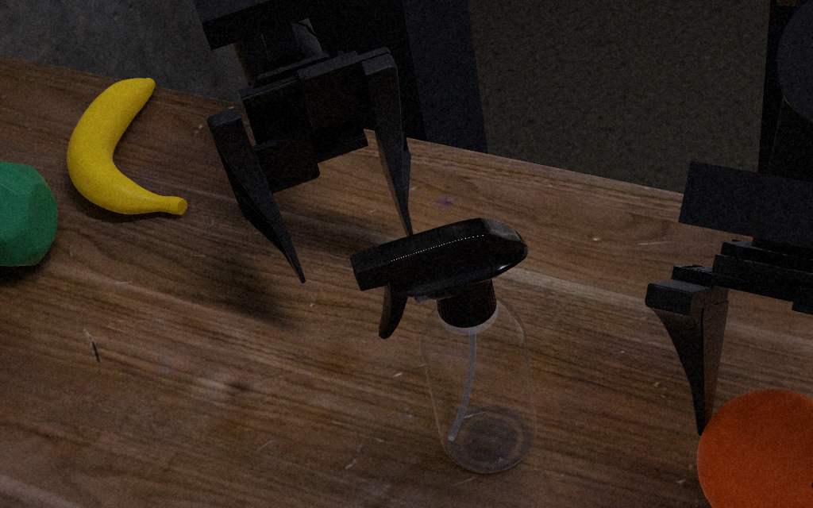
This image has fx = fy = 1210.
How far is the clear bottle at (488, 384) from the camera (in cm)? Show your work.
True span ≈ 5.9 cm
Edge pixels: (430, 394), (531, 378)
Span in the image = √((531 − 430)² + (394 − 378)²) = 102 px
Depth = focal length × true span / span in the image = 1210 × 5.9 / 102 = 70.0 cm
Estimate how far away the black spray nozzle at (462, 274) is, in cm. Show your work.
True span ≈ 7.8 cm
Edge pixels: (383, 297), (526, 257)
Span in the image = √((526 − 383)² + (297 − 257)²) = 148 px
Depth = focal length × true span / span in the image = 1210 × 7.8 / 148 = 63.8 cm
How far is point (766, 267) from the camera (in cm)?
51.4
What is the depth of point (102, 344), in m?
0.852
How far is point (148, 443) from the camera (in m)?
0.783
